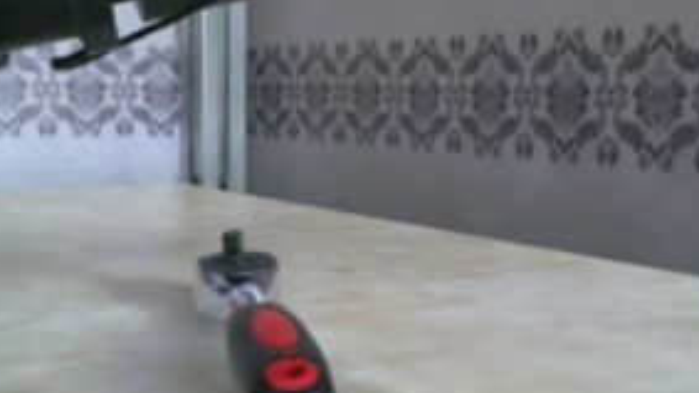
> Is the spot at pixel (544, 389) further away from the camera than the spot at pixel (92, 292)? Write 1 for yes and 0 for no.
0
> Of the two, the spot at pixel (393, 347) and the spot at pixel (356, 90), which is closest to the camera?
Pretty sure it's the spot at pixel (393, 347).
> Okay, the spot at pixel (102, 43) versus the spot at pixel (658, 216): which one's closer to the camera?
The spot at pixel (102, 43) is nearer.
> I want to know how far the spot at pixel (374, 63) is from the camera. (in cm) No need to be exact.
Looks like 68cm.
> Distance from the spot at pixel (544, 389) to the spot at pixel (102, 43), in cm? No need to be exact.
roughly 24cm
